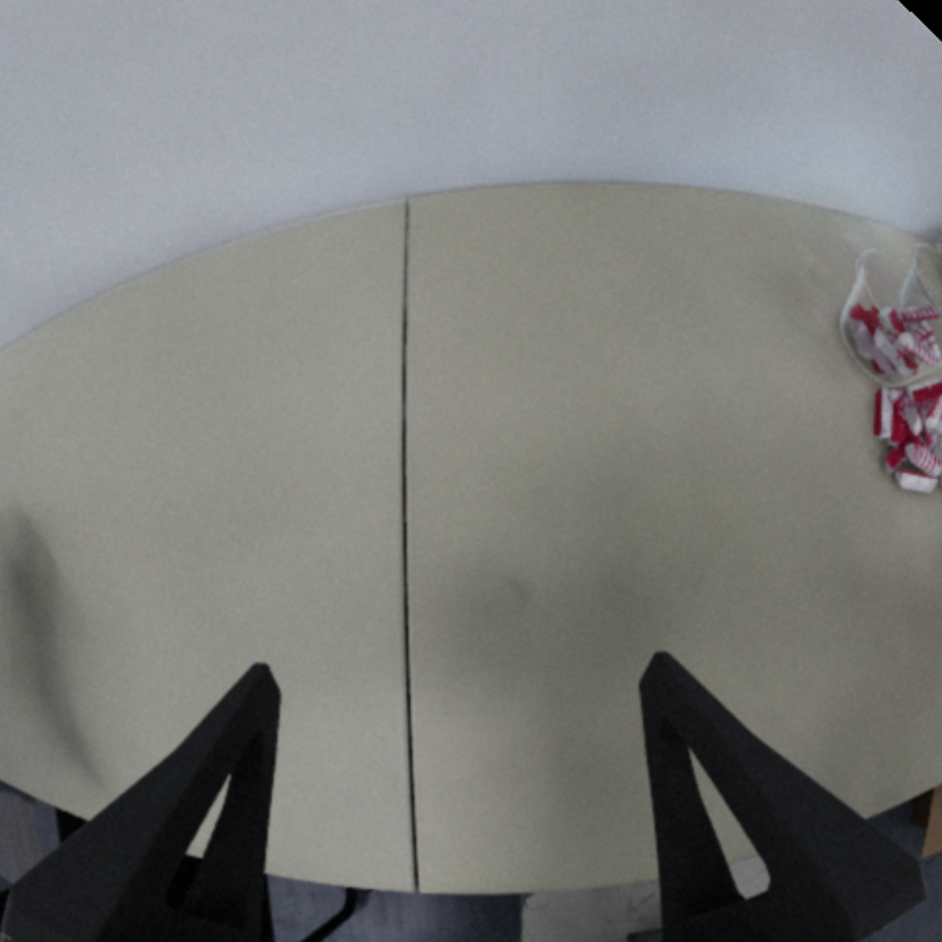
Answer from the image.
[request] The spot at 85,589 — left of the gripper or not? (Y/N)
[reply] Y
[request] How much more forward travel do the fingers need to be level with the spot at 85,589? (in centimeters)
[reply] 17.9cm
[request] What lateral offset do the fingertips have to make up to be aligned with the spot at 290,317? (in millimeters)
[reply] left: 141mm
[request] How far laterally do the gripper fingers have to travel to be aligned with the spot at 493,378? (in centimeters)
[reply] right: 3.2cm
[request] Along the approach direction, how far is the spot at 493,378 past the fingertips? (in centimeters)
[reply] 27.4cm
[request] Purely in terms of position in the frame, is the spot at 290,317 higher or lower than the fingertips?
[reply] higher
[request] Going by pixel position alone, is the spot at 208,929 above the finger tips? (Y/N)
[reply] N
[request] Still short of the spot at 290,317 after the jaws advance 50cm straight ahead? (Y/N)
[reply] N
